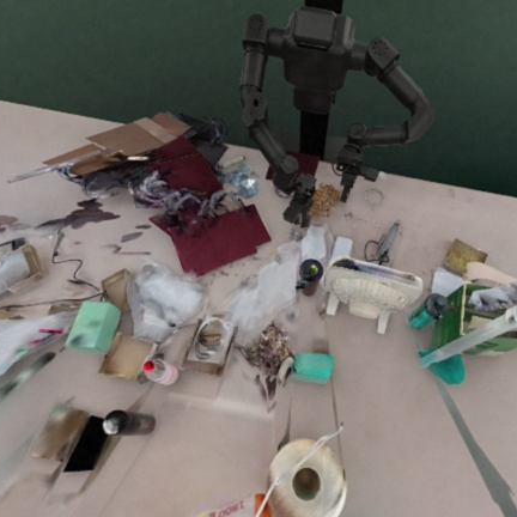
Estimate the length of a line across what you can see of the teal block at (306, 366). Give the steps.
Physical size ≈ 12.4 cm
Endpoints: (293, 364), (331, 370)
Size in pixels = √((331 - 293)² + (370 - 364)²) = 38 px
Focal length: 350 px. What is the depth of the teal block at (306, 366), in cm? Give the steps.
Distance = focal length · physical size / size in pixels = 350 · 12.4 / 38 = 114.2 cm
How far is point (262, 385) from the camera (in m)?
1.243
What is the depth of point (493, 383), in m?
1.282
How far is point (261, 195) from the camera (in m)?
1.606
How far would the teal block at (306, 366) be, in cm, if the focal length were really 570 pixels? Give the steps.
Distance = focal length · physical size / size in pixels = 570 · 12.4 / 38 = 186.0 cm
